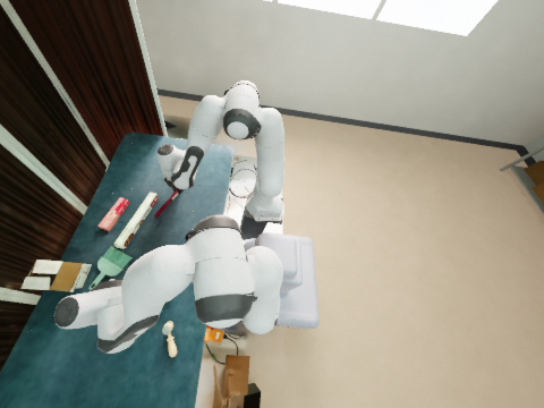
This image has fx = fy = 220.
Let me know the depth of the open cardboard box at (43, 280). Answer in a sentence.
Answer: The camera depth at the open cardboard box at (43, 280) is 67.0 cm.
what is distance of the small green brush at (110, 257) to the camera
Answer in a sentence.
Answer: The small green brush at (110, 257) sits 90.0 cm from the camera.
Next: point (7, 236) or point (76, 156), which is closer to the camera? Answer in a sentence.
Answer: For point (7, 236) versus point (76, 156), closer to the camera is point (7, 236).
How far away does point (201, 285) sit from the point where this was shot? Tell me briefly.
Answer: Point (201, 285) lies at roughly 36.8 cm from the camera.
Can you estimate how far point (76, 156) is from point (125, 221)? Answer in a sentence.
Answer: The segment joining point (125, 221) and point (76, 156) has a length of 80.5 cm.
